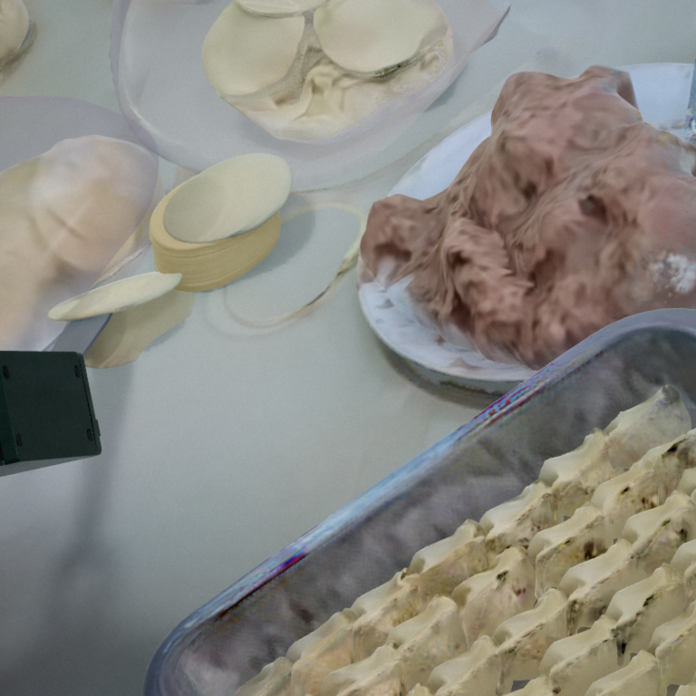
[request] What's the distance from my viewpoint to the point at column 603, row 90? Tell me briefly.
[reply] 126 cm.
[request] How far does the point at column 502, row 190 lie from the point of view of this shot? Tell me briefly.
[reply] Around 125 cm.
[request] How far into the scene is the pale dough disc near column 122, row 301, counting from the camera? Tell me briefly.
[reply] That's 135 cm.
